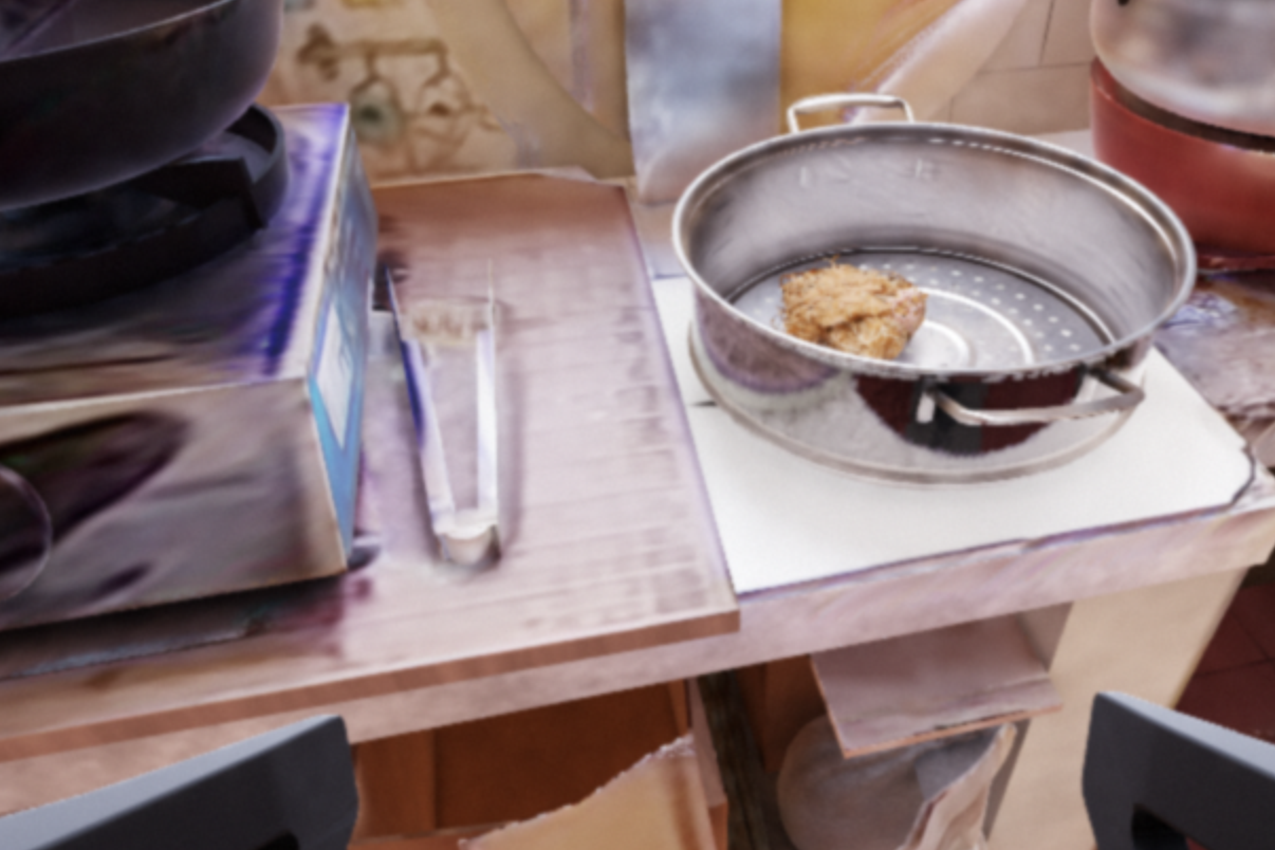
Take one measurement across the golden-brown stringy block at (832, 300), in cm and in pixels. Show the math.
Physical size ≈ 9.9 cm
Edge pixels: (780, 283), (917, 329)
Size in pixels = √((917 − 780)² + (329 − 283)²) = 145 px
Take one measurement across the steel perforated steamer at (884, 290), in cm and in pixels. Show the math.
Physical size ≈ 28.3 cm
Edge pixels: (672, 225), (1145, 372)
Size in pixels = √((1145 − 672)² + (372 − 225)²) = 495 px
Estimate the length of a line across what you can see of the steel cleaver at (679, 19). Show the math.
Physical size ≈ 11.8 cm
Edge pixels: (623, 19), (782, 19)
Size in pixels = 782 − 623 = 159 px
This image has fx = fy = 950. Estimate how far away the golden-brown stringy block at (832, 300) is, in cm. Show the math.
Depth = focal length × physical size / size in pixels = 950 × 9.9 / 145 = 64.9 cm
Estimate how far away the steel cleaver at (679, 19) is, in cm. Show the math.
Depth = focal length × physical size / size in pixels = 950 × 11.8 / 159 = 70.5 cm
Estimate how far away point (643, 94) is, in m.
0.713
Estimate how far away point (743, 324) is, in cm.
50.0
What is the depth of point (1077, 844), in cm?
80.4
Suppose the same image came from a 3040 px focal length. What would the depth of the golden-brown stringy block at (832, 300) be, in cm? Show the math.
Depth = focal length × physical size / size in pixels = 3040 × 9.9 / 145 = 207.6 cm
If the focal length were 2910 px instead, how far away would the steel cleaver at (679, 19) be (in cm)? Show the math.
Depth = focal length × physical size / size in pixels = 2910 × 11.8 / 159 = 216.0 cm
